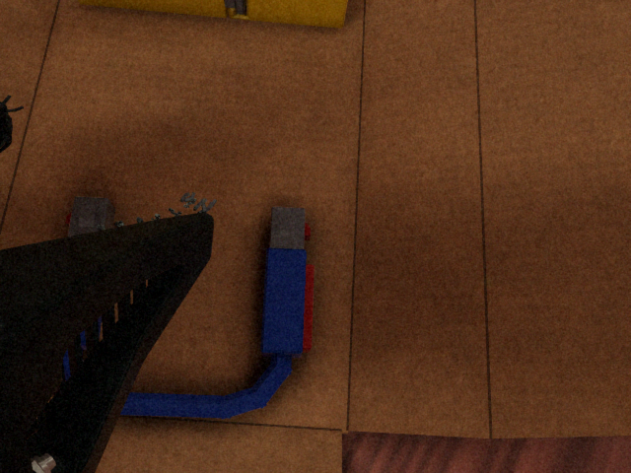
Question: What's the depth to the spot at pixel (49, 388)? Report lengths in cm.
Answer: 9.2 centimetres

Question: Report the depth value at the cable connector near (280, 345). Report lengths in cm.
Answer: 22.1 centimetres

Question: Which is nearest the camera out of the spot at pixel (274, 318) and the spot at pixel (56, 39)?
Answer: the spot at pixel (274, 318)

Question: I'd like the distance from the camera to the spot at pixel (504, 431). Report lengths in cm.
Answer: 20.6 centimetres

